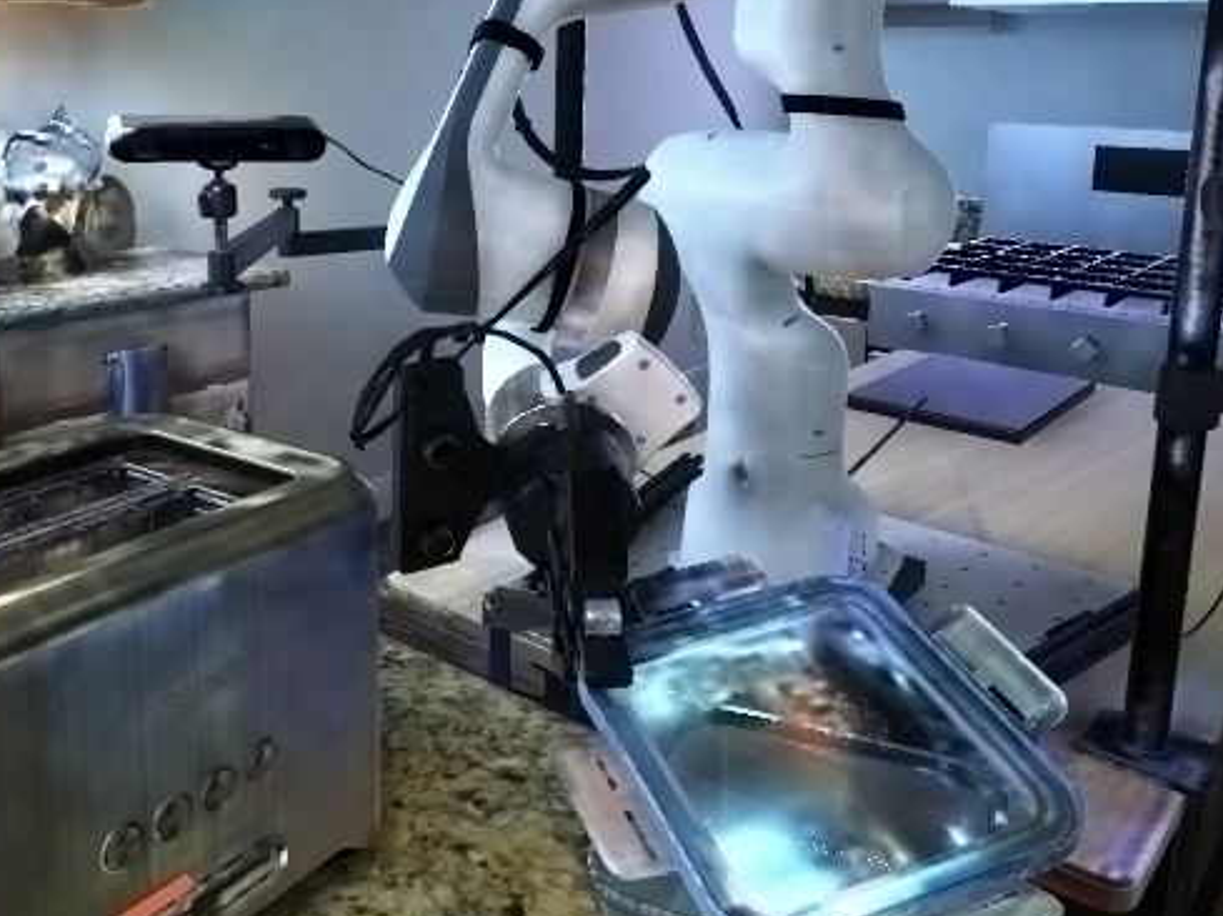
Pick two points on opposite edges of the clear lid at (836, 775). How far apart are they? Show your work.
Actual span ≈ 19.7 cm
Opposite edges: (592, 720), (1079, 831)
Span in pixels = sqrt((1079 - 592)^2 + (831 - 720)^2) = 499 px
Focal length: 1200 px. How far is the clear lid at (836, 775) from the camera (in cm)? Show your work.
Depth = focal length * actual span / span in pixels = 1200 * 19.7 / 499 = 47.4 cm
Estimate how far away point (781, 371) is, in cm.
91.8
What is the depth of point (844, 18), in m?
0.873
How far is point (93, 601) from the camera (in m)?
0.433
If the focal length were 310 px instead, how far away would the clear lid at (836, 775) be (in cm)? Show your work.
Depth = focal length * actual span / span in pixels = 310 * 19.7 / 499 = 12.2 cm
